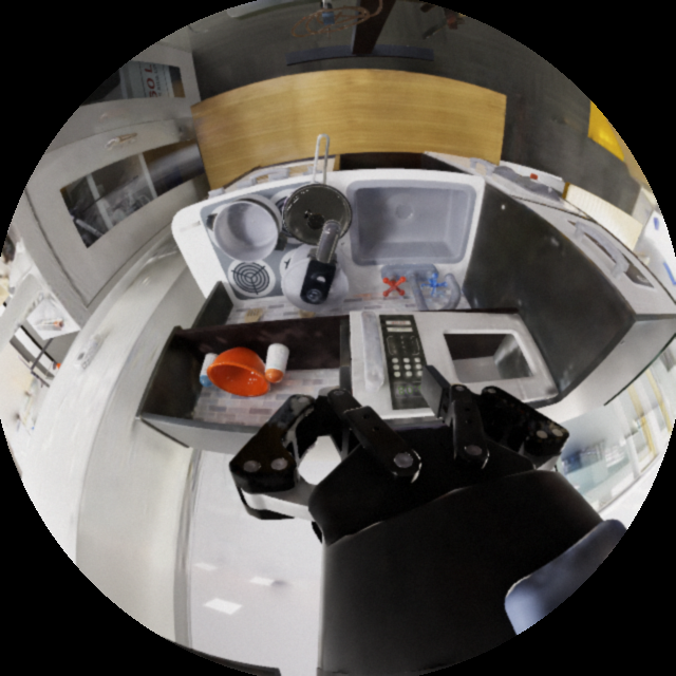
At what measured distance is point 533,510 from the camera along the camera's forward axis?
0.02 meters

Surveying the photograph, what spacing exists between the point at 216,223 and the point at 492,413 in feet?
1.52

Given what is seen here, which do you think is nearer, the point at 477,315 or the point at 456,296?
the point at 477,315

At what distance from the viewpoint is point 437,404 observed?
0.431 ft

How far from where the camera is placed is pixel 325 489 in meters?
0.06

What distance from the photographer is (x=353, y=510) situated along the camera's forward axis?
0.05m

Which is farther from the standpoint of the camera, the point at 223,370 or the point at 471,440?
the point at 223,370

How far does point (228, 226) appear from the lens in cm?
41.1

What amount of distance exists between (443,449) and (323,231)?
0.35 metres

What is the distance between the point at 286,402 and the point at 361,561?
3.29 inches

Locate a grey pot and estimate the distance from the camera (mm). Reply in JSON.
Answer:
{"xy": [235, 227], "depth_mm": 418}

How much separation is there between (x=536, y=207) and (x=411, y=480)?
43.5 centimetres

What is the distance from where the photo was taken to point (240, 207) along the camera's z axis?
385 millimetres

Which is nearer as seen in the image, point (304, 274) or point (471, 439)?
point (471, 439)

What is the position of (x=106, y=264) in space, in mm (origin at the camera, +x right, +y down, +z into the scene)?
(-638, -202, 415)

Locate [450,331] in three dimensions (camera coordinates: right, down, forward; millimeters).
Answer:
(149, -9, 293)

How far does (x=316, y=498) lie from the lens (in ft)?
0.20

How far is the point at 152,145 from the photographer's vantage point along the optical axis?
1.531 ft

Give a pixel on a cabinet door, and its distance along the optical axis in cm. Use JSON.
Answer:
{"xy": [157, 165], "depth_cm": 53.2}
